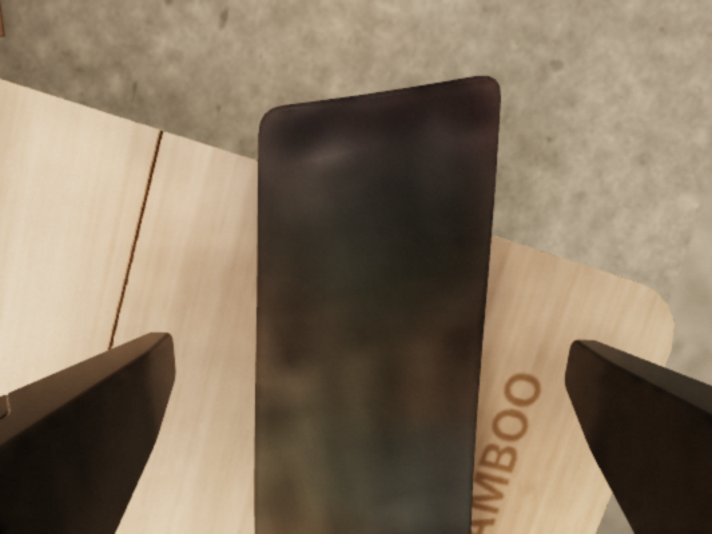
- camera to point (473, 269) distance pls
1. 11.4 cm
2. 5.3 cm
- 1. 11.4 cm
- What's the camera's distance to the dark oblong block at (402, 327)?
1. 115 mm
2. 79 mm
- 1. 115 mm
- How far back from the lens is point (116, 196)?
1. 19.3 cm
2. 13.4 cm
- 2. 13.4 cm
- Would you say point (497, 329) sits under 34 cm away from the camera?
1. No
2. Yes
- 2. Yes
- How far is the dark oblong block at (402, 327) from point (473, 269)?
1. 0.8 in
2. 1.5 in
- 1. 0.8 in
